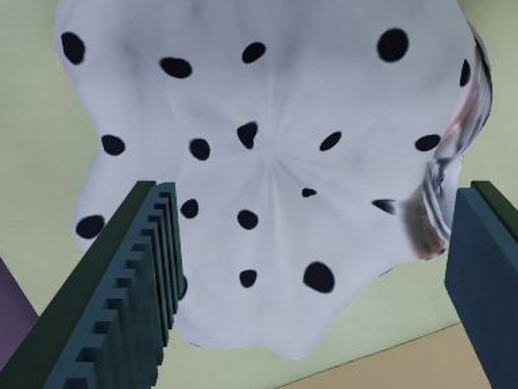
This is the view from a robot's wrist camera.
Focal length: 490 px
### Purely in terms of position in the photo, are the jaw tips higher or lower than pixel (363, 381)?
higher

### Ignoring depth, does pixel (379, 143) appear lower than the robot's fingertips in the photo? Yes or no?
no

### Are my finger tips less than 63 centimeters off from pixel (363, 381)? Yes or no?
yes

